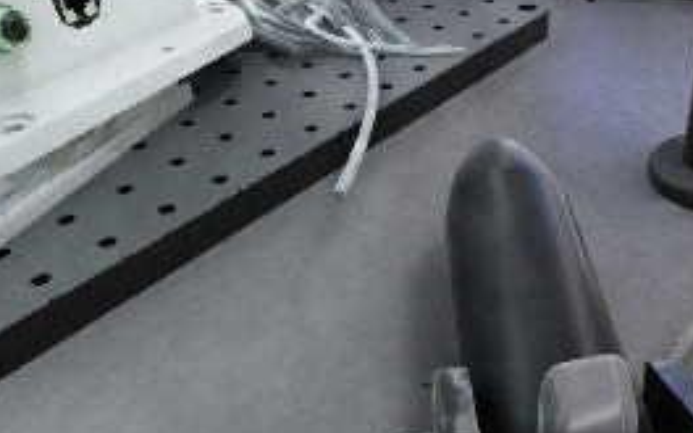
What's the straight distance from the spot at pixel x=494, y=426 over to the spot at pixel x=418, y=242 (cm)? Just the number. 13.5
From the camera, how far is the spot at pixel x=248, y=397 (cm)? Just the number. 22.1
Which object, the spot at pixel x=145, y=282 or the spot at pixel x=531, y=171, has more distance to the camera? spot at pixel x=145, y=282
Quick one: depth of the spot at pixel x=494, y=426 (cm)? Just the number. 14.6
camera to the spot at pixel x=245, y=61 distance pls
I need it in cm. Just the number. 40.0
